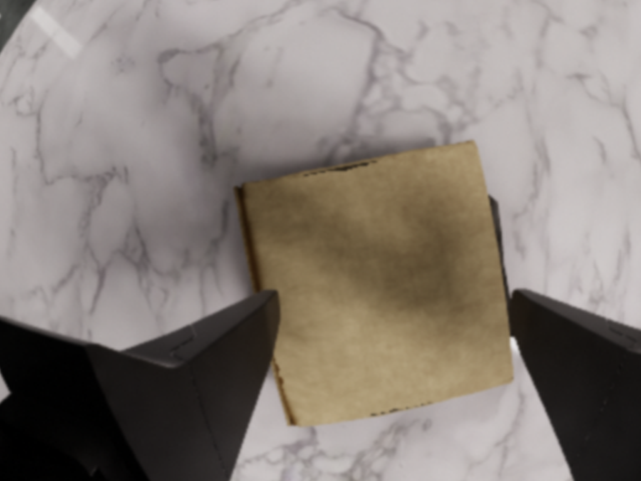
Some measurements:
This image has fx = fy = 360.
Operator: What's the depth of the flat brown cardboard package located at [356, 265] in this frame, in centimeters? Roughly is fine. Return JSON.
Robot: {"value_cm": 14}
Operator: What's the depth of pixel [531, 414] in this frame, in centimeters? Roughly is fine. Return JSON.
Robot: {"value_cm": 17}
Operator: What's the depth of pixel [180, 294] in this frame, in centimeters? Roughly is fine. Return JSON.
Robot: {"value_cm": 19}
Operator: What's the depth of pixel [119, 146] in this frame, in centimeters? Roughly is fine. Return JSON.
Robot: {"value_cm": 19}
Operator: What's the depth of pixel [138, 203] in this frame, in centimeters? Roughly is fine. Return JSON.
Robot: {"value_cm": 19}
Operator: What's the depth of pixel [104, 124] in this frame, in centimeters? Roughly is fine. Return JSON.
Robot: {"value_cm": 19}
